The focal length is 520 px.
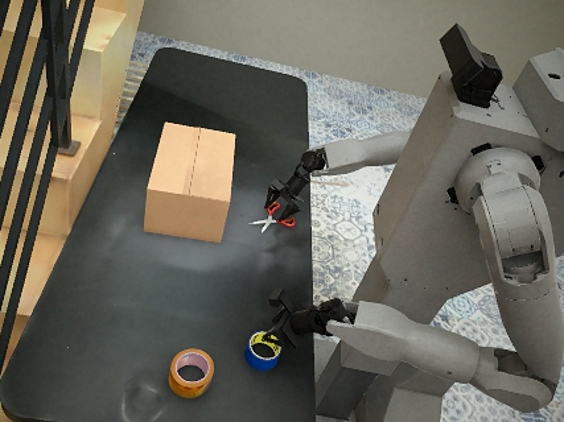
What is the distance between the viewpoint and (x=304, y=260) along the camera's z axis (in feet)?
5.39

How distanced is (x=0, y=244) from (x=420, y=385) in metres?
1.33

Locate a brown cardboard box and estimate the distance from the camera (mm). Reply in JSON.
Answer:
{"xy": [190, 165], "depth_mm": 1575}

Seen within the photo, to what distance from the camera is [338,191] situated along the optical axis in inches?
123.34

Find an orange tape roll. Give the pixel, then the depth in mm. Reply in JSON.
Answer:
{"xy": [206, 365], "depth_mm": 1250}

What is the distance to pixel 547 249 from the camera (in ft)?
2.96

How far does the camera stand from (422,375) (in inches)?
63.15

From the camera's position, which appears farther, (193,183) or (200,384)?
(193,183)

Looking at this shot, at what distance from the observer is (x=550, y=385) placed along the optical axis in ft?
3.58

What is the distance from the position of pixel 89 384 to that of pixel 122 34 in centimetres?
109.2

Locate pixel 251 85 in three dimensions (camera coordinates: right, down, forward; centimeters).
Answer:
(-14.0, -58.3, 238.7)

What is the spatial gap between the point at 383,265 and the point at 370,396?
2.355ft

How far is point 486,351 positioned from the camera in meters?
1.14

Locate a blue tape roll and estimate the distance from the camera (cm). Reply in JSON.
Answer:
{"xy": [262, 364], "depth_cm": 130.1}

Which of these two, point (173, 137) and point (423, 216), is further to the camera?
point (173, 137)

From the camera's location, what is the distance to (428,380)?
5.318ft

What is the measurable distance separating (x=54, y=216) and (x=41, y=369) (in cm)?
47.9

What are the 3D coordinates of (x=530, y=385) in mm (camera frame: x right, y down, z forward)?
(520, 367, 1087)

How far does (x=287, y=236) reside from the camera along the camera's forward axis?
170.5 centimetres

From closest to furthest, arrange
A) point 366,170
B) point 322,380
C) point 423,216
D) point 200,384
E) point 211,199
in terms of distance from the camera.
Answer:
point 423,216 → point 200,384 → point 211,199 → point 322,380 → point 366,170
